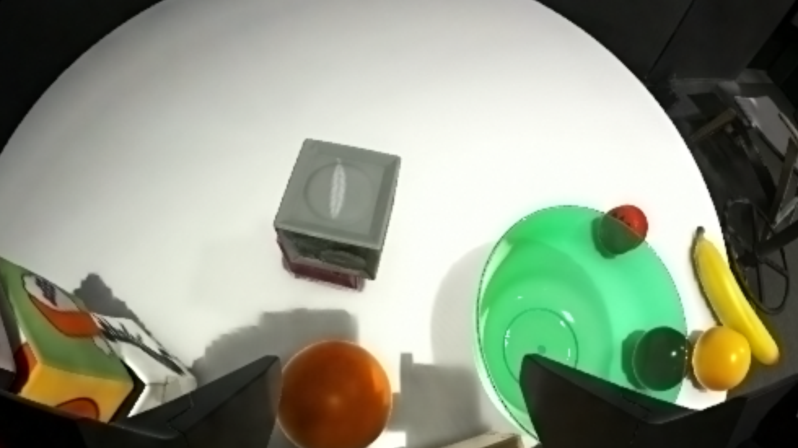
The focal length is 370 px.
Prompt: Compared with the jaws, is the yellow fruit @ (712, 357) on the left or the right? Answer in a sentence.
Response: With respect to the fingers, the yellow fruit @ (712, 357) is located on the right.

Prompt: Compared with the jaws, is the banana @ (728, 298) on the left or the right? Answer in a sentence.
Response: With respect to the fingers, the banana @ (728, 298) is located on the right.

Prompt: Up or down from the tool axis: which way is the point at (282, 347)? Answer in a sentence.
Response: For pointing at the point at (282, 347), the required vertical shift in the gripper's frame is down.

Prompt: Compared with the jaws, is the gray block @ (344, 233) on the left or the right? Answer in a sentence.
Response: With respect to the fingers, the gray block @ (344, 233) is located on the left.

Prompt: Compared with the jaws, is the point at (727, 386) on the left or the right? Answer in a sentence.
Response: With respect to the fingers, the point at (727, 386) is located on the right.

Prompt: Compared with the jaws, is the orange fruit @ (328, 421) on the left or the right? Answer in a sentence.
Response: With respect to the fingers, the orange fruit @ (328, 421) is located on the left.

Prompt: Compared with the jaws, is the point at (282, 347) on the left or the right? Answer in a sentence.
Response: With respect to the fingers, the point at (282, 347) is located on the left.

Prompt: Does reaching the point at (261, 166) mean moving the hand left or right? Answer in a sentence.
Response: Measured against the claw, the point at (261, 166) lies left.

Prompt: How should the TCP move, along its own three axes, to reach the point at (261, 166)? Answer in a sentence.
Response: The fingertips will meet the point at (261, 166) after a gripper-frame move of 11.2 cm left, 6.8 cm up and 23.8 cm forward.

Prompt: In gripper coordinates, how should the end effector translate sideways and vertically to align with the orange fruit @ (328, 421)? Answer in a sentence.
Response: Aligning the claw with the orange fruit @ (328, 421) in the tool frame takes 3.3 cm left and 6.3 cm down.

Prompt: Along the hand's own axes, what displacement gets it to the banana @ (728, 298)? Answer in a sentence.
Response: In the end effector's own frame, reaching the banana @ (728, 298) takes a move of 33.6 cm right, 3.2 cm down and 13.6 cm forward.

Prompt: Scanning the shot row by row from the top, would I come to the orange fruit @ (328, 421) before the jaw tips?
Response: No.

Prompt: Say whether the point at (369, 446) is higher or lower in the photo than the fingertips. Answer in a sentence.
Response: In the photo, the point at (369, 446) appears lower than the fingertips.

